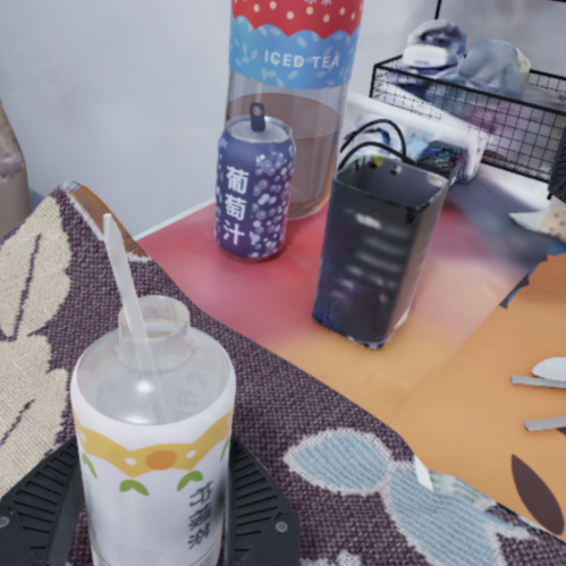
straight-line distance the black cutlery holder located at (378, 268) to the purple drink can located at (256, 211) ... 5.0 inches
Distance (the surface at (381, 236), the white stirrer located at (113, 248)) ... 9.4 inches
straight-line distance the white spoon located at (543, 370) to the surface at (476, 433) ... 3.6 inches
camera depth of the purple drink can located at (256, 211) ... 19.5 inches
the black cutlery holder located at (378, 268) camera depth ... 16.4 inches
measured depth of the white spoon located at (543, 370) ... 17.8 inches
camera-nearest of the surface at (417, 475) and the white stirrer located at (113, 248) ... the white stirrer located at (113, 248)
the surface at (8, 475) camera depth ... 13.3 inches
